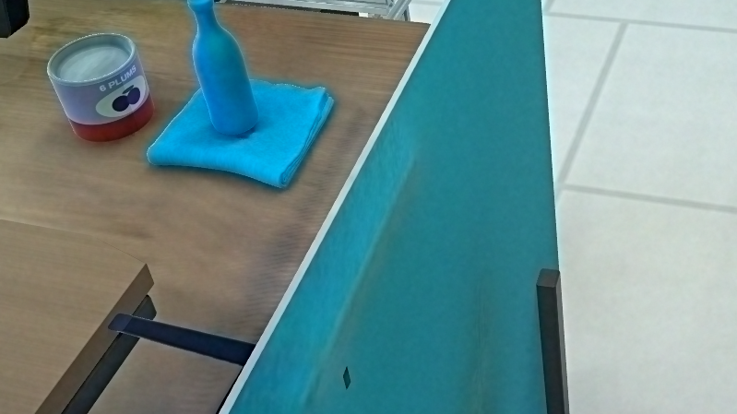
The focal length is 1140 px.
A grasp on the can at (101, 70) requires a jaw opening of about 0.06 metres.
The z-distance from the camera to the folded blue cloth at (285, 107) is 0.86 metres.
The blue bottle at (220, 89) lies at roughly 0.80 metres from the camera.
